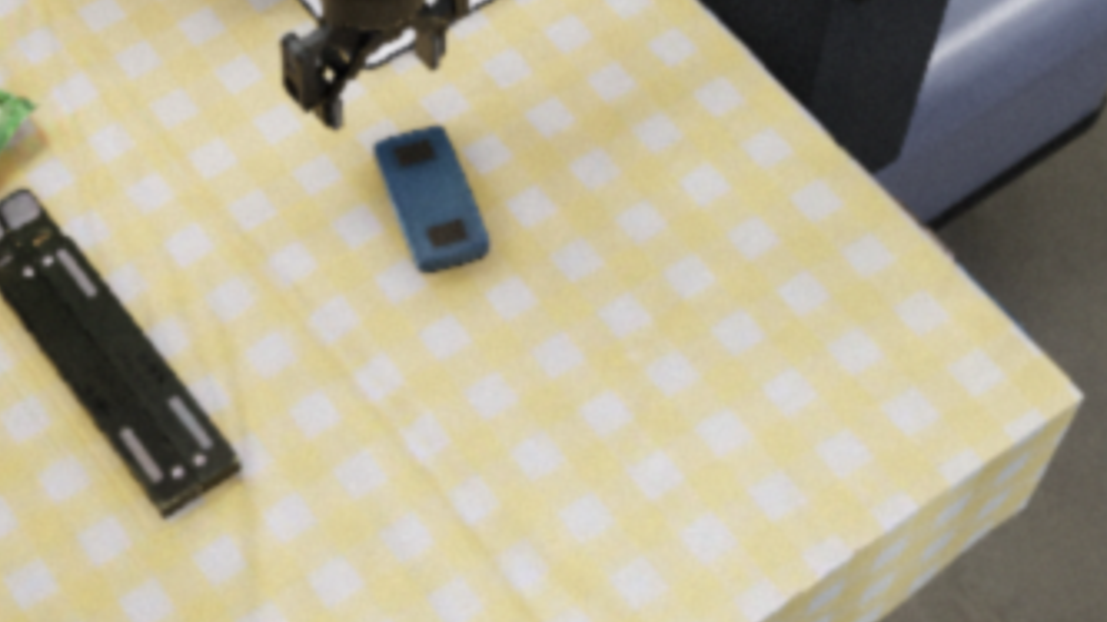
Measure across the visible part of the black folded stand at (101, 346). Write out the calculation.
Real size ≈ 6.5 cm
Endpoints: (60, 377), (136, 320)
Apparent size = √((136 − 60)² + (377 − 320)²) = 95 px
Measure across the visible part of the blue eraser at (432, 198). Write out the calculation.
Real size ≈ 5.7 cm
Endpoints: (392, 213), (468, 185)
Apparent size = √((468 − 392)² + (213 − 185)²) = 81 px
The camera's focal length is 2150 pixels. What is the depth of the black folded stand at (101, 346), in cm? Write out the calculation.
Distance = focal length × real size ÷ apparent size = 2150 × 6.5 ÷ 95 = 147.1 cm
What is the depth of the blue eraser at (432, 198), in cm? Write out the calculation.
Distance = focal length × real size ÷ apparent size = 2150 × 5.7 ÷ 81 = 151.3 cm
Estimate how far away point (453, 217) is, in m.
1.50
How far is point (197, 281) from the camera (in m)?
1.51
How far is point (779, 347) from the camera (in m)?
1.45
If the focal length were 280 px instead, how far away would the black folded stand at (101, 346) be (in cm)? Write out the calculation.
Distance = focal length × real size ÷ apparent size = 280 × 6.5 ÷ 95 = 19.2 cm
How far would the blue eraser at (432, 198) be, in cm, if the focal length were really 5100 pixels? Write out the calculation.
Distance = focal length × real size ÷ apparent size = 5100 × 5.7 ÷ 81 = 358.9 cm
